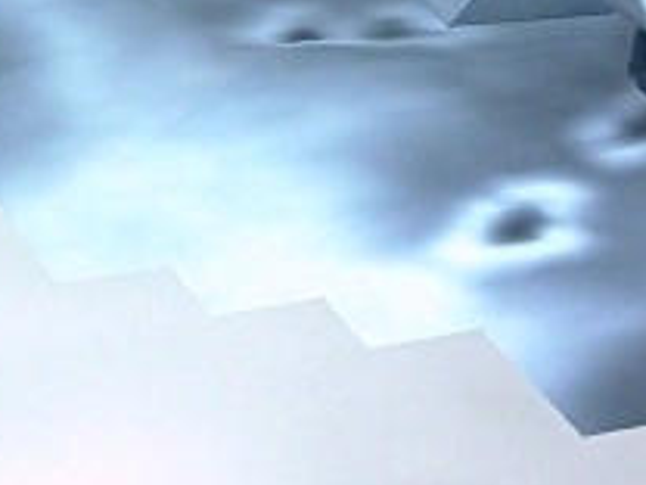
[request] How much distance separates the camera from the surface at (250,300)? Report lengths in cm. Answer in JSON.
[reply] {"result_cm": 46.8}
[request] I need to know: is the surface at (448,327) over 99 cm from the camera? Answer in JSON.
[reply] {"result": false}
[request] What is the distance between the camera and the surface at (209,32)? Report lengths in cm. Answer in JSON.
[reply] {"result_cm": 54.4}
